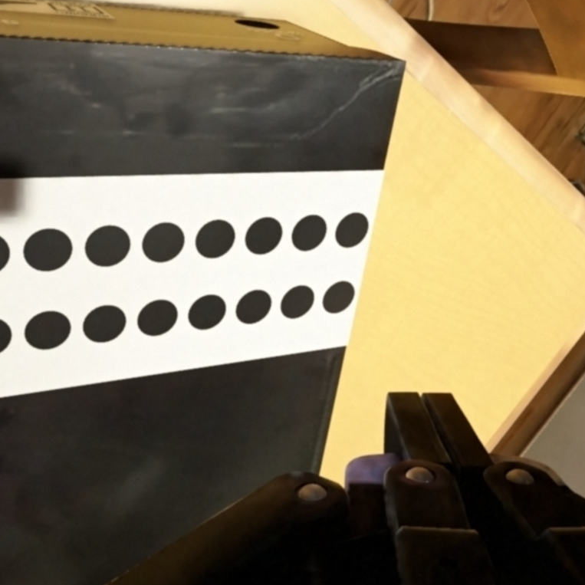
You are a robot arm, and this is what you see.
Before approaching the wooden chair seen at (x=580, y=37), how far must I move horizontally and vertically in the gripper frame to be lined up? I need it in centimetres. right by 15.3cm, up by 11.3cm
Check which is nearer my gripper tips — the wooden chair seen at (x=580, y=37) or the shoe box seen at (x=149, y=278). the shoe box
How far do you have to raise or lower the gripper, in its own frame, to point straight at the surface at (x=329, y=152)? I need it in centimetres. up by 5.1cm
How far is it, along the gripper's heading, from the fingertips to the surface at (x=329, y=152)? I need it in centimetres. 19.2cm
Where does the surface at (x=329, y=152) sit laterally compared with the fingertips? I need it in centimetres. left by 0.8cm
